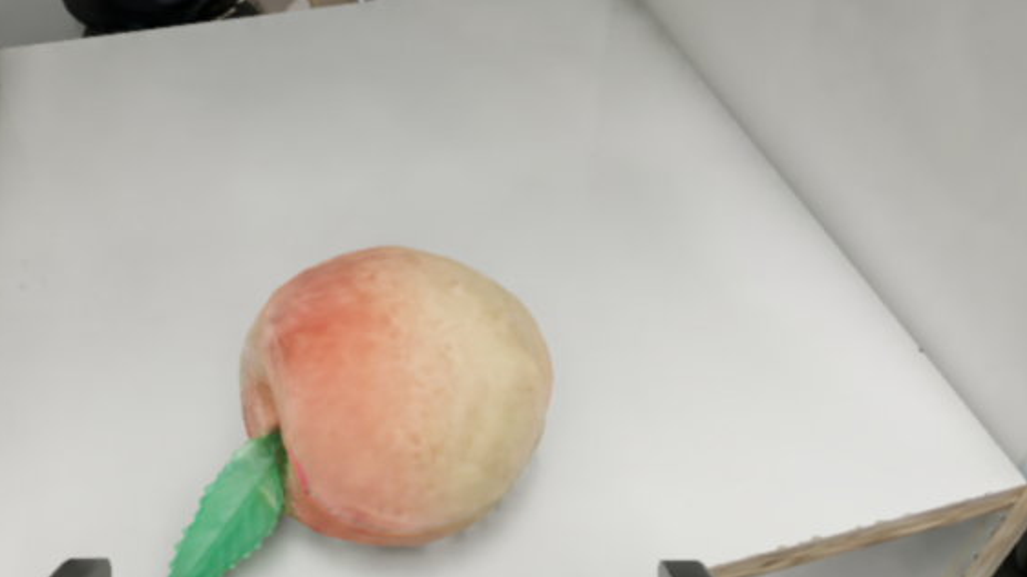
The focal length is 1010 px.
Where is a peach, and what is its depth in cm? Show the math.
Pixel: (338, 411)
Endpoints: (299, 273), (373, 545)
Apparent size = sqrt((373 - 299)**2 + (545 - 273)**2) = 282 px
True size ~ 6.4 cm
Depth = focal length * true size / apparent size = 1010 * 6.4 / 282 = 22.9 cm
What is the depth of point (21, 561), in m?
0.256
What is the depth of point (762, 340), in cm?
31.1
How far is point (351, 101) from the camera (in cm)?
40.5
